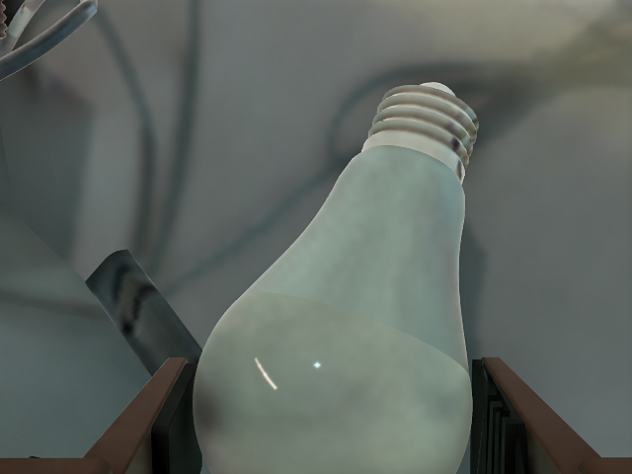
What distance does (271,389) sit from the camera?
5.22 inches

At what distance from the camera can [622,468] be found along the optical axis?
100 mm

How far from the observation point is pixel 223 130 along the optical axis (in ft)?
0.83

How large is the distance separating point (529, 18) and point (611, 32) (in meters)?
0.02

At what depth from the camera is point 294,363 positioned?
0.13 meters

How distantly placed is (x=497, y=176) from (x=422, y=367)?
0.329 ft

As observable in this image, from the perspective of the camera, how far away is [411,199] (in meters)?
0.16

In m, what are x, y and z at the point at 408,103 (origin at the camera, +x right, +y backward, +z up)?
(0.022, -0.173, 0.032)

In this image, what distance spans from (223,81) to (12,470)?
0.17m

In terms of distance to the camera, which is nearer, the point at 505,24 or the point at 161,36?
the point at 505,24

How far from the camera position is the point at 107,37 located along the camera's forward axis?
0.27 metres

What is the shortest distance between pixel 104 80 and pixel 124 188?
0.134ft

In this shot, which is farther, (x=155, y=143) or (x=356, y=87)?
(x=155, y=143)

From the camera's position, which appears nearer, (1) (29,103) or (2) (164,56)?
(2) (164,56)

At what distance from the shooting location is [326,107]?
9.39 inches

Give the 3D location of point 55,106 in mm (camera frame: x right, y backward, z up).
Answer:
(-101, -282, 51)

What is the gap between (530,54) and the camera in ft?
0.70
